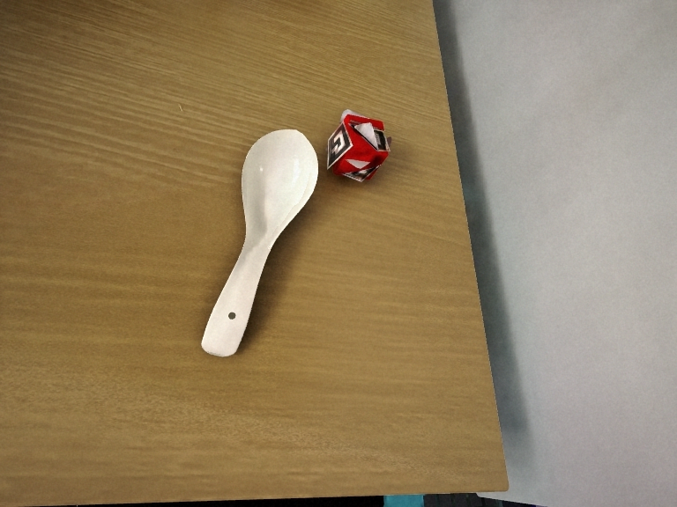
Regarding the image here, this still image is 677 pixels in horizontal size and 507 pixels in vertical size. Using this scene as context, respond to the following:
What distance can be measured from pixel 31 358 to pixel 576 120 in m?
0.391

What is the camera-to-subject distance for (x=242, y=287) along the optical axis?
0.217 meters

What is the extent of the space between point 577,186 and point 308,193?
0.213 metres

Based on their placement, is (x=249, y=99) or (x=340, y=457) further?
(x=249, y=99)

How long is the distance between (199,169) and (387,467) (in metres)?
0.204

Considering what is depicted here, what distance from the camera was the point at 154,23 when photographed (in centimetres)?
28.7

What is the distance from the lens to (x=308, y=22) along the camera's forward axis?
13.77 inches

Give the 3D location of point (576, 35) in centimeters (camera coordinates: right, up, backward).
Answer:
(20.1, 18.4, -34.3)

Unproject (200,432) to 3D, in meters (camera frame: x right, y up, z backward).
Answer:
(-0.065, -0.085, -0.193)

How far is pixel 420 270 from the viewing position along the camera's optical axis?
0.923 ft

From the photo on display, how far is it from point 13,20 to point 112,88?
0.228 feet

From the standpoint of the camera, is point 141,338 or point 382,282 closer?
point 141,338

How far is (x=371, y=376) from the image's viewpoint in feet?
0.774

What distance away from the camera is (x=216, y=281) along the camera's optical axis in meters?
0.226

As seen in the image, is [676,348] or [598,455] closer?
[676,348]

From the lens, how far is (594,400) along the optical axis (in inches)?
10.65

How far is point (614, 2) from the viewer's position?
1.028 ft
